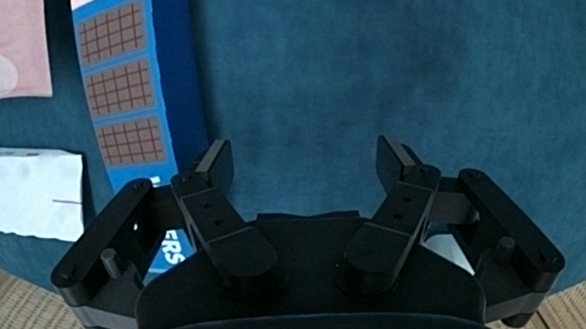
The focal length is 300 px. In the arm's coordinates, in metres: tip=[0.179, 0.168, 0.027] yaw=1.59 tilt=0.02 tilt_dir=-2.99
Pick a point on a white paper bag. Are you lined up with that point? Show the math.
White paper bag: pixel (40, 194)
Going straight down, the gripper lands at: (303, 129)
Gap right in the picture ≈ -0.231 m
Gap up in the picture ≈ -0.050 m
Picture right, in the arm's axes = (cos(yaw), sin(yaw)) = (cos(1.59), sin(1.59)) = (-0.019, 1.000)
Picture up, in the arm's axes = (-sin(yaw), cos(yaw)) = (-1.000, -0.019)
Move = gap right × picture right + gap up × picture up = -0.231 × (-0.019, 1.000) + (-0.050) × (-1.000, -0.019) = (0.054, -0.230) m
Target = tip + move = (0.179, 0.168) + (0.054, -0.230) = (0.233, -0.062) m
Length of the move = √(0.054² + (-0.230)²) = 0.236 m
Lined up (within 0.02 m)? 0.236 ≥ 0.02, so no
